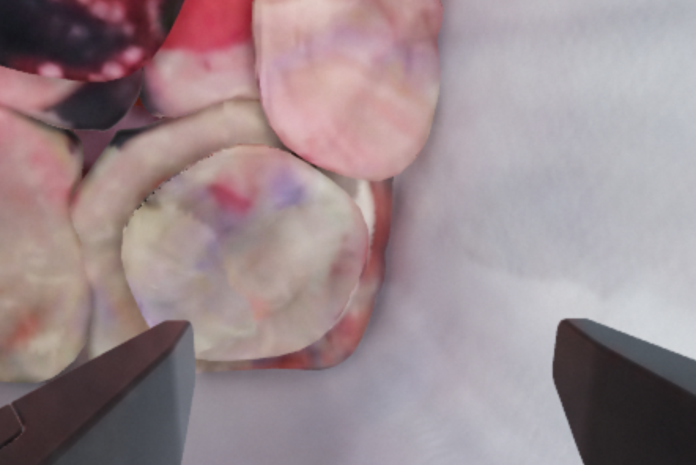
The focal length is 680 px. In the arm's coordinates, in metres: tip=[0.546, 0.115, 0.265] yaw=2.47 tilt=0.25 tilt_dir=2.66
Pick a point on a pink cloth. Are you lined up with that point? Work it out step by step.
Pink cloth: pixel (339, 26)
Going straight down, the gripper lands at: (206, 136)
Offset right in the picture ~ 0.062 m
Offset up in the picture ~ 0.053 m
Picture right, in the arm's axes = (cos(yaw), sin(yaw)) = (cos(2.47), sin(2.47)) = (-0.783, 0.622)
Picture up, in the arm's axes = (-sin(yaw), cos(yaw)) = (-0.622, -0.783)
Move = offset right * picture right + offset up * picture up = 0.062 * (-0.783, 0.622) + 0.053 * (-0.622, -0.783) = (-0.082, -0.003) m
Target = tip + move = (0.546, 0.115) + (-0.082, -0.003) = (0.464, 0.112) m
Length of the move = sqrt((-0.082)**2 + (-0.003)**2) = 0.082 m
Lined up (within 0.02 m)? 0.082 >= 0.02, so no
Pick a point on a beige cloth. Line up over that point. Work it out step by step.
Beige cloth: pixel (252, 297)
Going straight down, the gripper lands at: (206, 136)
Offset right in the picture ~ 0.017 m
Offset up in the picture ~ -0.076 m
Picture right, in the arm's axes = (cos(yaw), sin(yaw)) = (cos(2.47), sin(2.47)) = (-0.783, 0.622)
Picture up, in the arm's axes = (-sin(yaw), cos(yaw)) = (-0.622, -0.783)
Move = offset right * picture right + offset up * picture up = 0.017 * (-0.783, 0.622) + (-0.076) * (-0.622, -0.783) = (0.034, 0.070) m
Target = tip + move = (0.546, 0.115) + (0.034, 0.070) = (0.580, 0.185) m
Length of the move = sqrt(0.034**2 + 0.070**2) = 0.078 m
Already lined up (within 0.02 m)? 0.078 >= 0.02, so no
